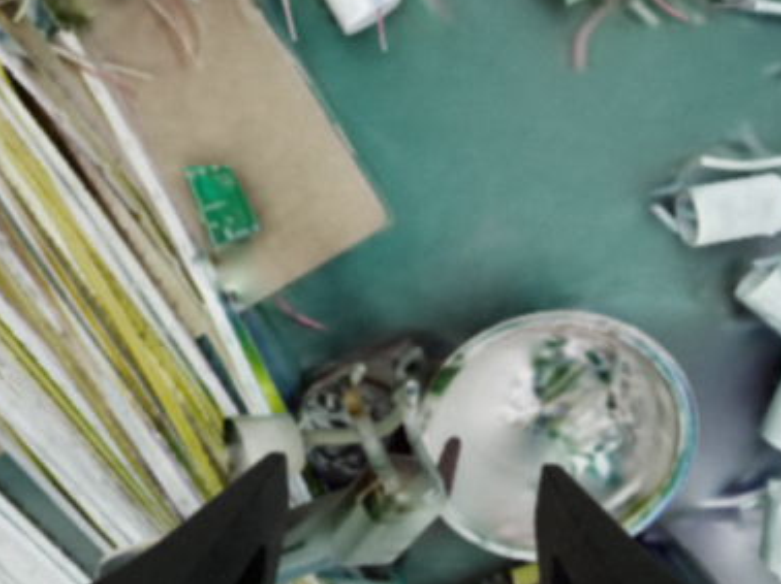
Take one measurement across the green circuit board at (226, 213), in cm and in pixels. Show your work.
Physical span ≈ 3.4 cm
Edge pixels: (208, 167), (237, 239)
Span in the image = √((237 - 208)² + (239 - 167)²) = 78 px
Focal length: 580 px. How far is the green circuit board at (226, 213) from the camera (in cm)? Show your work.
Depth = focal length · physical span / span in the image = 580 · 3.4 / 78 = 25.3 cm
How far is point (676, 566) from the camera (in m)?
0.289
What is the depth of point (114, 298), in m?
0.276
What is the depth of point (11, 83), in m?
0.248
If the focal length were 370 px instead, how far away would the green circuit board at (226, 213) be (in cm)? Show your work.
Depth = focal length · physical span / span in the image = 370 · 3.4 / 78 = 16.1 cm
